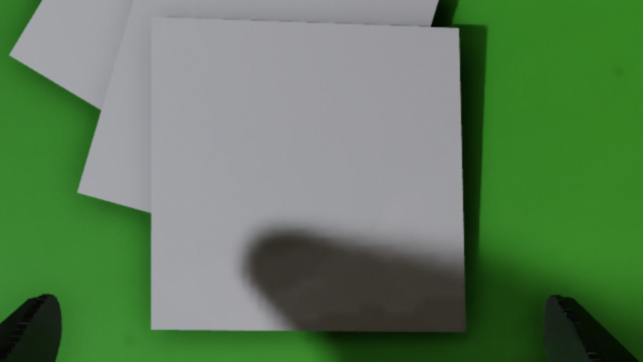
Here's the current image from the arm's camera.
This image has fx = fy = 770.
If I'm looking through this camera, how far away is the paper label at (287,201), in meters? About 0.122 m from the camera.
Would you say pixel (438,257) is less than 0.06 m from the gripper's fingertips? (Y/N) Y.
how far from pixel (349,332) are the gripper tips right now
Use meters. Around 0.030 m to pixel (349,332).
For this frame, decide whether the end effector is aligned with pixel (641,145) to within 0.029 m. (Y/N) N.
how far ahead along the gripper direction is pixel (641,145)
Use meters. Approx. 0.036 m.
